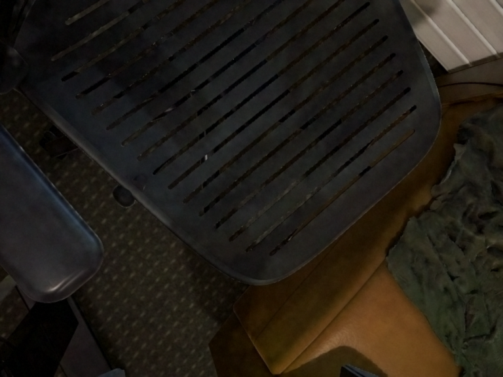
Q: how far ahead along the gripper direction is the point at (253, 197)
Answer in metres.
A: Close to 0.408 m.
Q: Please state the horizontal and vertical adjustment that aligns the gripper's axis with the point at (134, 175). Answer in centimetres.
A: In the gripper frame, pointing the fingers straight at the point at (134, 175) calls for a shift of 12.2 cm to the left and 11.7 cm down.
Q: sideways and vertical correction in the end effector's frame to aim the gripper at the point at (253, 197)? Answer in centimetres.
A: The sideways and vertical offset from the gripper's axis to the point at (253, 197) is 2.3 cm to the right and 16.6 cm down.
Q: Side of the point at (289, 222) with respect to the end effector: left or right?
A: The answer is right.
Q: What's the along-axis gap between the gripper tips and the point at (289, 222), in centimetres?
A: Around 39.7 cm forward.
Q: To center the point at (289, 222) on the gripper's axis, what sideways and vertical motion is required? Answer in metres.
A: In gripper coordinates, pointing the fingers straight at the point at (289, 222) calls for a shift of 0.070 m to the right and 0.197 m down.
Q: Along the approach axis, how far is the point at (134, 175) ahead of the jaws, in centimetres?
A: Still 38.6 cm.
